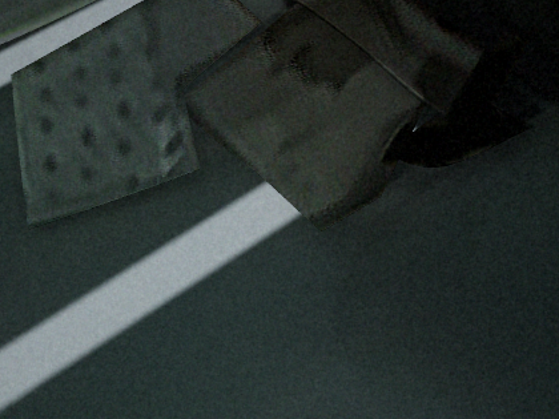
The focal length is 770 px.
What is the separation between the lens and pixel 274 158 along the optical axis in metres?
0.45

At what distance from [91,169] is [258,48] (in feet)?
0.45

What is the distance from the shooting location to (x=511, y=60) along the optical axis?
0.48 m

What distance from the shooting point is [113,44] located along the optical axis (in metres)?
0.52

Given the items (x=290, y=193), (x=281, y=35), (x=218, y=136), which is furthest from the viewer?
(x=281, y=35)

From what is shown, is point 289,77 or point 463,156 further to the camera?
point 289,77

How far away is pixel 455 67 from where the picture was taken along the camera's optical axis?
467 mm

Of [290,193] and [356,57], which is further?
[356,57]

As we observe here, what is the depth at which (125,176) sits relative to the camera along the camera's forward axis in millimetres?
455

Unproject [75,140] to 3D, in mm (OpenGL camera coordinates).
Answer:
(-124, 42, -475)

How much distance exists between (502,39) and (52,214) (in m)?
0.30

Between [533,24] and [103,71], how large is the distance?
39.4cm

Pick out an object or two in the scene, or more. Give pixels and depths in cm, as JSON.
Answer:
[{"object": "card", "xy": [350, 133], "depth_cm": 45.5}]

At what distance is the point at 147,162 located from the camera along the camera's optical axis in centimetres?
45.8

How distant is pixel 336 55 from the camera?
49.5 centimetres

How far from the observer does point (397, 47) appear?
1.588 feet

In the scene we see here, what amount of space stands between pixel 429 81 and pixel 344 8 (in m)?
0.09

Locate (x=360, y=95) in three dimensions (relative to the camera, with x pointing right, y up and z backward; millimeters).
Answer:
(49, 70, -472)
